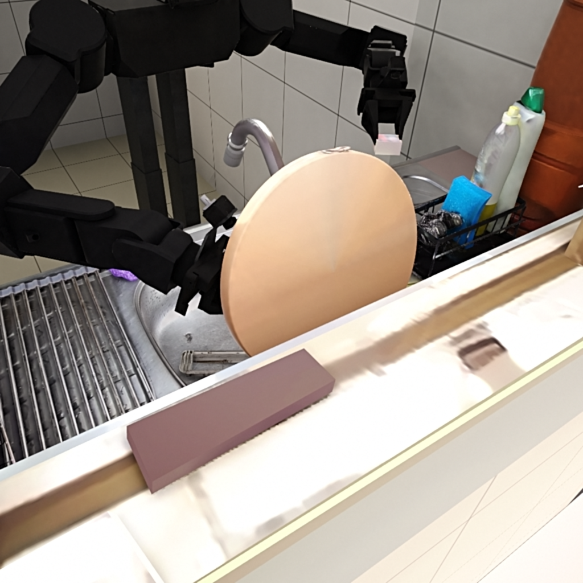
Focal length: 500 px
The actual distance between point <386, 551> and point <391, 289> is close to 0.270 m.
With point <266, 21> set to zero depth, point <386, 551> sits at -0.526 m.
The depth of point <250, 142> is 2.268 m.
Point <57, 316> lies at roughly 0.795 m from the camera.
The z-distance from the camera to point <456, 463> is 0.457 m.
